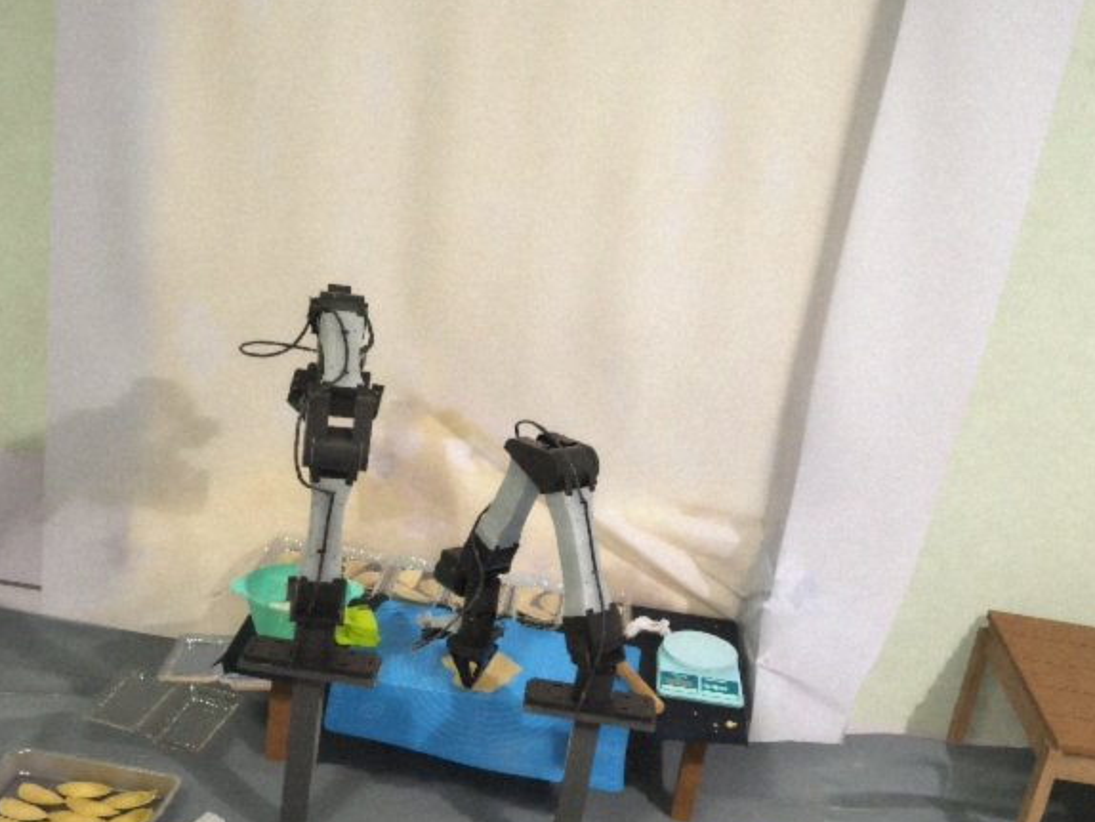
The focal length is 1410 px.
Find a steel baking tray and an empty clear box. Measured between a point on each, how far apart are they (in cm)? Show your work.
Steel baking tray: pixel (48, 763), depth ≈ 234.0 cm
Empty clear box: pixel (191, 727), depth ≈ 256.3 cm
Difference in the image plane ≈ 16.6 cm
Depth difference = 256.3 - 234.0 = 22.3 cm
Distance = sqrt(difference in the image plane^2 + depth difference^2) = sqrt(16.6^2 + 22.3^2) = 27.8 cm
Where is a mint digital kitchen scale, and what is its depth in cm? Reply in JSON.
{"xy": [687, 670], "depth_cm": 260.5}
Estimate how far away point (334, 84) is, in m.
2.48
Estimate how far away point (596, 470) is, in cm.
220.1
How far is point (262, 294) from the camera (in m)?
2.63
